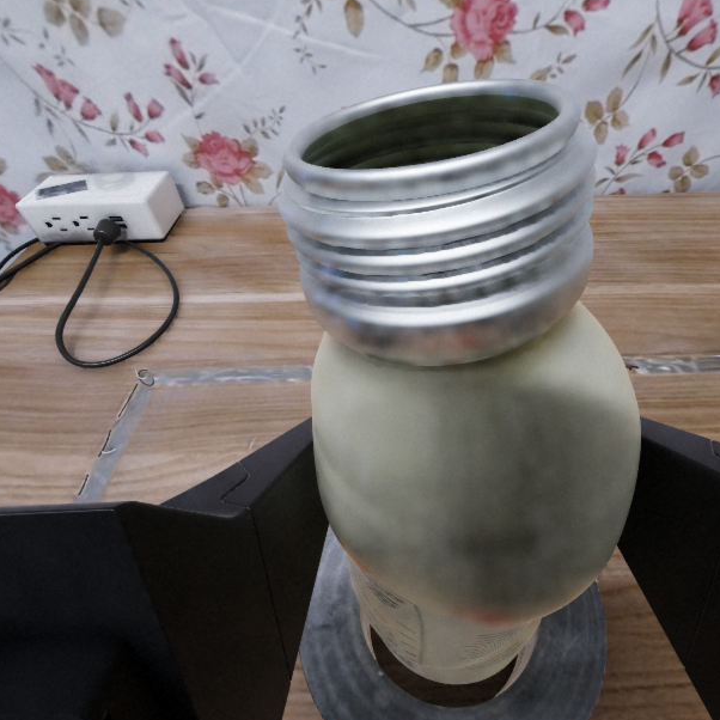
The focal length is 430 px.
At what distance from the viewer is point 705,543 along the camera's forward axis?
0.197 ft

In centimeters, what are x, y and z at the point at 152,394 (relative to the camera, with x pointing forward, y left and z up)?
(35.4, 16.0, -2.9)

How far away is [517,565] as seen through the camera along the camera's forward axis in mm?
60

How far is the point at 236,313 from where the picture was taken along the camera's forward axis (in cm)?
41.3

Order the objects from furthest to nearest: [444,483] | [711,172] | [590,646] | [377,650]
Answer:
[711,172] > [377,650] > [590,646] > [444,483]

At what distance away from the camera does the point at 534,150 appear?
4.0 centimetres

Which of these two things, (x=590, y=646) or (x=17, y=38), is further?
(x=17, y=38)

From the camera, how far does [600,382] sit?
6.1 centimetres

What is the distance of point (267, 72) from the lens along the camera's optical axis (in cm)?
44.7

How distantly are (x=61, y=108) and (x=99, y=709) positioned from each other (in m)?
0.61

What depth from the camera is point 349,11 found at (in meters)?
0.41

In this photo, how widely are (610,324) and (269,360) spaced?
0.29m

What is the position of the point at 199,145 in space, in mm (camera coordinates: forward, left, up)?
(508, 171, 230)

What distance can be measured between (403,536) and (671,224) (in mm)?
526

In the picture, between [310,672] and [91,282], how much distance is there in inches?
17.28

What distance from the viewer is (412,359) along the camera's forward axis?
0.169 feet

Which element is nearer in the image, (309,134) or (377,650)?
(309,134)
